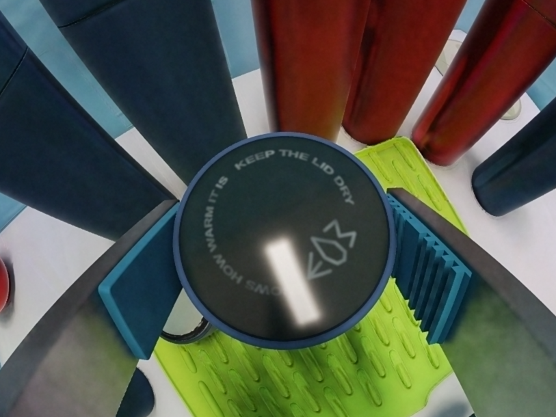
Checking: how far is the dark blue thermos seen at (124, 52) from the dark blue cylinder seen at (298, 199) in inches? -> 3.2 inches.
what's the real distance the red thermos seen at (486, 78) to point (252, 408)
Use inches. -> 12.2 inches.
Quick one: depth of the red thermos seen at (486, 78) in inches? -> 4.8 inches.
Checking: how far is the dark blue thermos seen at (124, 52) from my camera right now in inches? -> 2.8 inches.
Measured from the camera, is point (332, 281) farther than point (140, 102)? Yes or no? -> No.
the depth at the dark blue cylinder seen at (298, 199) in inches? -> 2.8 inches.
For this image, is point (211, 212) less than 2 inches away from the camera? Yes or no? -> No.
